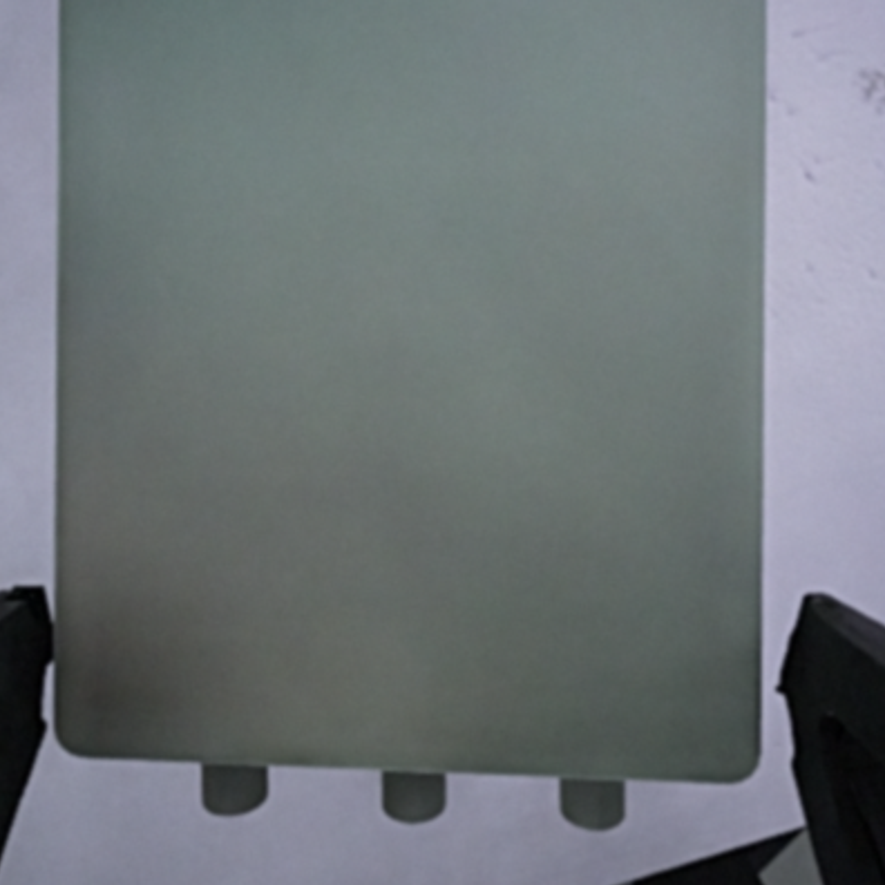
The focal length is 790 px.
> I need the distance from the fingertips to the grey-green box at pixel x=358, y=407. Report lengths in centimeters. No need to be exact. Digits only.
3
> Determine if the end effector, advanced 10 centimeters along its pointing direction, would still be short of the spot at pixel x=345, y=863. Answer yes or no.
no
> Operator question: how far should I jog the arm left/right and up/down to center on the spot at pixel x=345, y=863 in centimeters? No need to be exact.
3 to the left / 18 down
